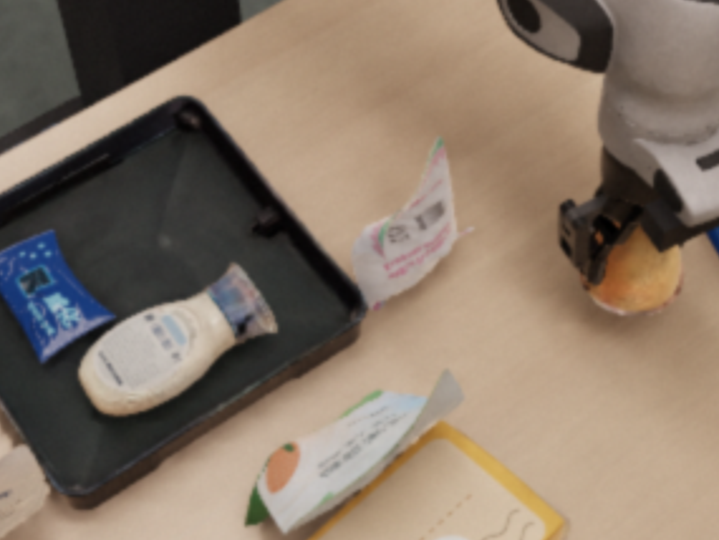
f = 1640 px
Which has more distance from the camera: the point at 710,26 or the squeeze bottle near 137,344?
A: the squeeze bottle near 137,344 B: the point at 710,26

A

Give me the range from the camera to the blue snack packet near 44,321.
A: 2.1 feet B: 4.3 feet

B

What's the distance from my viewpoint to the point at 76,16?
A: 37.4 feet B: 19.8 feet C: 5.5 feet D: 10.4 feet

C

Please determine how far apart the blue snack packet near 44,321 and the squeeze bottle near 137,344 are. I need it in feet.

0.3 feet

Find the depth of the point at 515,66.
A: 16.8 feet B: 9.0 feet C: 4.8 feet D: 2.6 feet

C

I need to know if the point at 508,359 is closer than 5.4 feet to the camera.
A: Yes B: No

A

